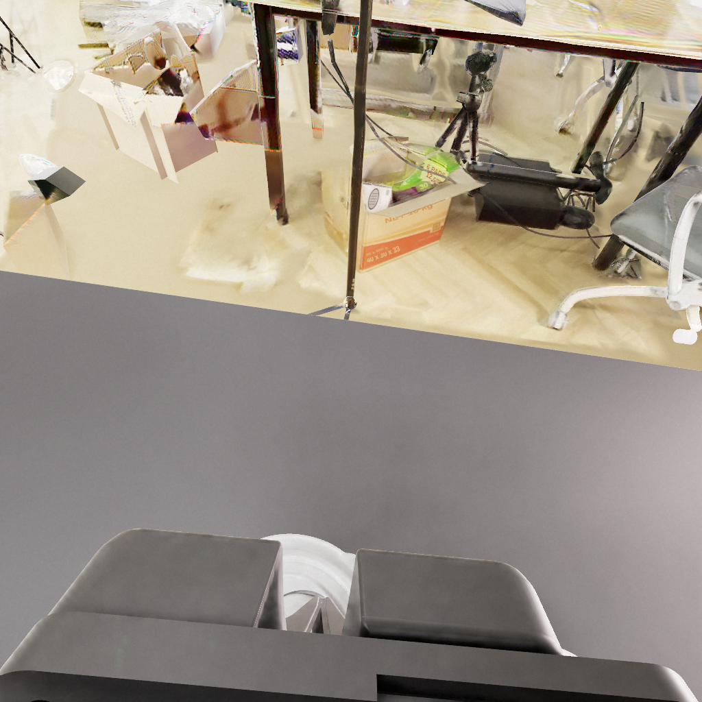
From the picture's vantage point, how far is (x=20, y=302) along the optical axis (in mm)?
540

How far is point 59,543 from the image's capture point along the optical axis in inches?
14.91

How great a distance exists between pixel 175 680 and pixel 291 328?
514 millimetres

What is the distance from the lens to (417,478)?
43.3 cm

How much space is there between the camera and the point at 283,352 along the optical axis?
0.517 meters

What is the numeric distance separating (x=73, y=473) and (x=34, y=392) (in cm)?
11.9

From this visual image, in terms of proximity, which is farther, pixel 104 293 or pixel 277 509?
pixel 104 293

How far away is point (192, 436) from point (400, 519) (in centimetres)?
23.4

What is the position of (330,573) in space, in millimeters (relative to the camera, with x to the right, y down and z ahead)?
(-8, 90, 168)

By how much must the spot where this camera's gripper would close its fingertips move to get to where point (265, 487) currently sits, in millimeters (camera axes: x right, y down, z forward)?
(-76, 50, 276)

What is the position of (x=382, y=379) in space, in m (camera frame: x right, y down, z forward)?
(0.038, 0.034, 0.502)

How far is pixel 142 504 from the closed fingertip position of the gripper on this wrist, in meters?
0.329

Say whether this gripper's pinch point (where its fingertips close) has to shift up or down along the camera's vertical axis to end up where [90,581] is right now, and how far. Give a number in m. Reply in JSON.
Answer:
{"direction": "up", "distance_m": 0.066}

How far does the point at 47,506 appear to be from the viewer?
0.396 m

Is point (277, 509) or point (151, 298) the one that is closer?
point (277, 509)

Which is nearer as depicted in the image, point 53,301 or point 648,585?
point 648,585

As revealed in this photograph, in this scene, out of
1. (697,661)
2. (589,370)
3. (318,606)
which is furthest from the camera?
(589,370)

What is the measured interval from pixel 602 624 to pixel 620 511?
0.364 ft

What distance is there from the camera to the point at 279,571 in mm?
48

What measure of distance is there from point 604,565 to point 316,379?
346mm

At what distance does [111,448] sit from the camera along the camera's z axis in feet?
1.421

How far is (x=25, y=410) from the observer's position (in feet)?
1.486

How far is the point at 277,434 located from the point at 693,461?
0.464m

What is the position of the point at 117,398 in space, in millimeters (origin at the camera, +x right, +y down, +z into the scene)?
(-264, 54, 467)

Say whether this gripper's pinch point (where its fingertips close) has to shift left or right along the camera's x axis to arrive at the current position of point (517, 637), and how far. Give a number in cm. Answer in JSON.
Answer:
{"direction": "right", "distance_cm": 2.6}

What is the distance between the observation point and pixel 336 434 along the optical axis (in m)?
0.457

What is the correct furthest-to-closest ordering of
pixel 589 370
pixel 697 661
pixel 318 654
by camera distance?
pixel 589 370 → pixel 697 661 → pixel 318 654
